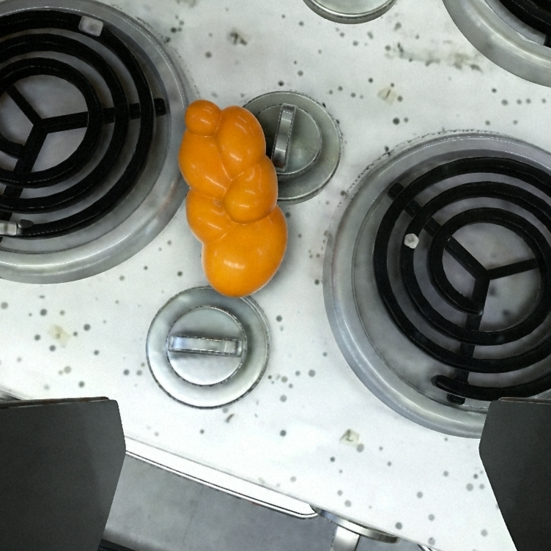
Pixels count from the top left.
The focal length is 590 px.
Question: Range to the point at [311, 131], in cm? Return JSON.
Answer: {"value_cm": 25.9}

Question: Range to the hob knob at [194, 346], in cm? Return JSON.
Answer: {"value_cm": 23.4}

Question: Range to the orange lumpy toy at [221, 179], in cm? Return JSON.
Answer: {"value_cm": 23.8}

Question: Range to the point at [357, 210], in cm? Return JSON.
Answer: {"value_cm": 25.3}

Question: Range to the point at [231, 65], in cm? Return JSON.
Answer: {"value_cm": 27.6}

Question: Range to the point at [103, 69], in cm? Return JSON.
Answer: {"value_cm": 25.5}

